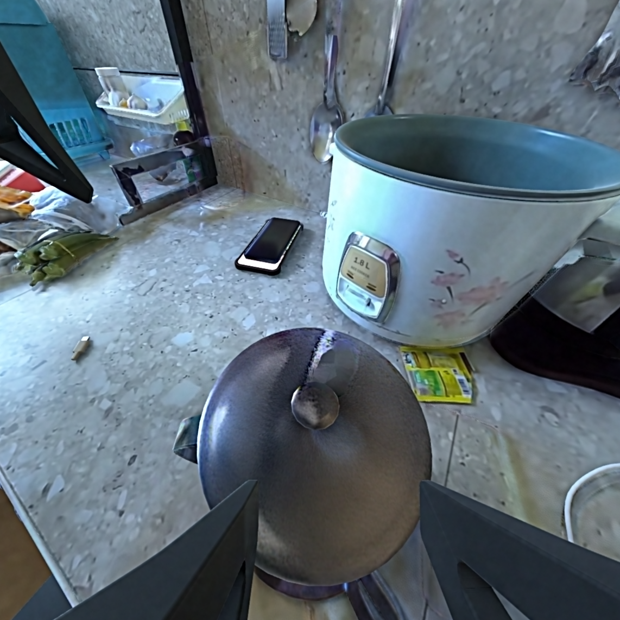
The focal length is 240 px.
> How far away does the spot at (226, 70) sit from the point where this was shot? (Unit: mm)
Somewhere near 454 millimeters.
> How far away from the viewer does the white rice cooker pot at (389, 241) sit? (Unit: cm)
21.5 centimeters or so.
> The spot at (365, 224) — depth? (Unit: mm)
About 223 millimeters.
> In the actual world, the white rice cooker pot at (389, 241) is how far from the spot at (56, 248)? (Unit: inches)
I'd say 19.9 inches.
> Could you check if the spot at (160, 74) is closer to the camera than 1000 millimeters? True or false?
True.
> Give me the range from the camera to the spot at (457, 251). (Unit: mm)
Depth: 195 millimeters.
